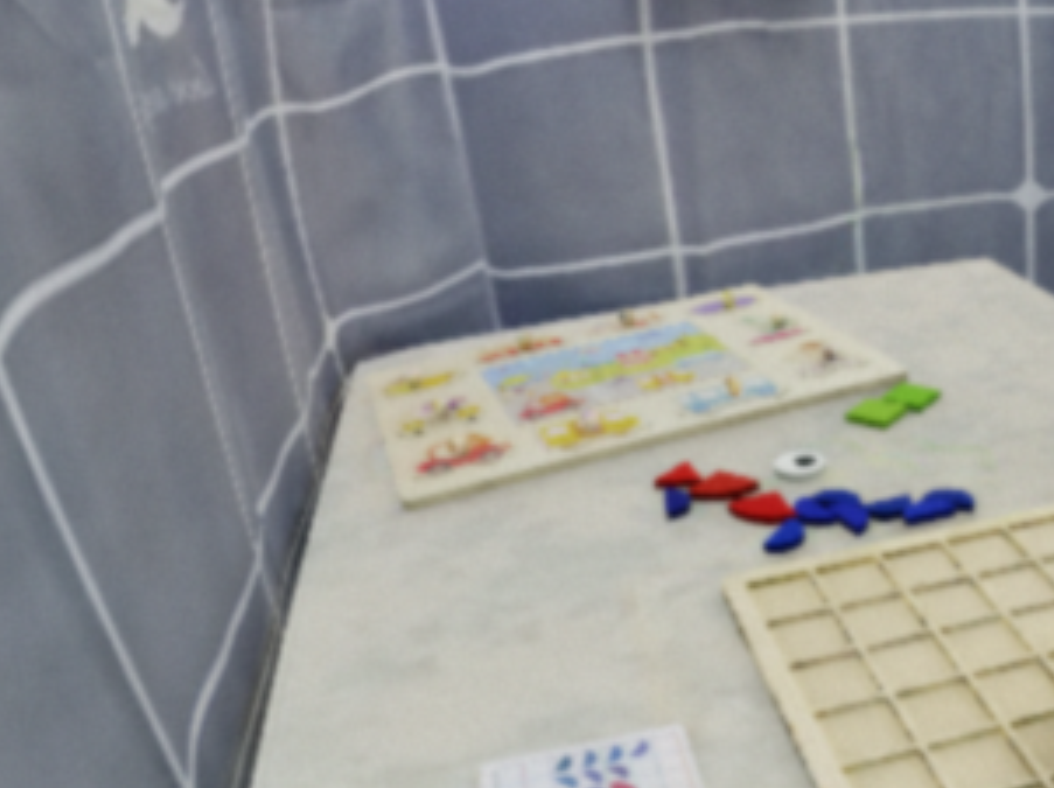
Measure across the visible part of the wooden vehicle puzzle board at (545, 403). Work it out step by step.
True size ≈ 29.1 cm
Endpoints: (385, 444), (839, 330)
Apparent size = √((839 − 385)² + (444 − 330)²) = 468 px
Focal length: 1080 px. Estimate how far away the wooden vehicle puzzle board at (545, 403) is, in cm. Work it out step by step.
Depth = focal length × true size ÷ apparent size = 1080 × 29.1 ÷ 468 = 67.2 cm
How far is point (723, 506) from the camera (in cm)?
50.5
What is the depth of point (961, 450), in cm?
52.9
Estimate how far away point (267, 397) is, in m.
0.529
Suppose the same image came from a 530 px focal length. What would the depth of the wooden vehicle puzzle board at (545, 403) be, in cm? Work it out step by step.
Depth = focal length × true size ÷ apparent size = 530 × 29.1 ÷ 468 = 33.0 cm
